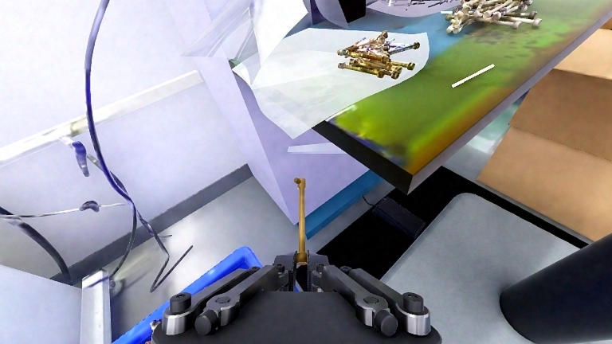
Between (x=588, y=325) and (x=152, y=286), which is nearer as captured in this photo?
(x=588, y=325)

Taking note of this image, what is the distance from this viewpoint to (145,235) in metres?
1.179

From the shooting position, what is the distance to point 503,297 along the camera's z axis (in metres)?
0.570

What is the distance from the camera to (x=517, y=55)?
1.035 feet

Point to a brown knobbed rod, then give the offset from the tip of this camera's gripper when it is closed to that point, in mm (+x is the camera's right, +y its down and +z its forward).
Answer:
[301,259], offset (0, 0, -12)

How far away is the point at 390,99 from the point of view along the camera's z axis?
0.292 m

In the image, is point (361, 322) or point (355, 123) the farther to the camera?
point (355, 123)

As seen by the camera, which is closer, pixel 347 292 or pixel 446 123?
pixel 347 292

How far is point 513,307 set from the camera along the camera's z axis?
0.525 m

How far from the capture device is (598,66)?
0.487 meters

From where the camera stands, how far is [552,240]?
65.8 centimetres

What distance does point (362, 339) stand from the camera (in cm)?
6.7

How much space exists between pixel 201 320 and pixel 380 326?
0.182ft

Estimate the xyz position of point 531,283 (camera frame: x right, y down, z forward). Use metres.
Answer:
(0.495, 0.245, 0.479)

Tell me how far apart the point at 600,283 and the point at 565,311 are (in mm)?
108

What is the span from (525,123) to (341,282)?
113.1 centimetres

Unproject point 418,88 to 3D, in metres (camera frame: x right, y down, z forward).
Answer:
(0.154, -0.113, 0.298)

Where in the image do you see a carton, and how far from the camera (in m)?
[564, 185], 0.847 m

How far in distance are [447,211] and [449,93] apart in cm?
63.1
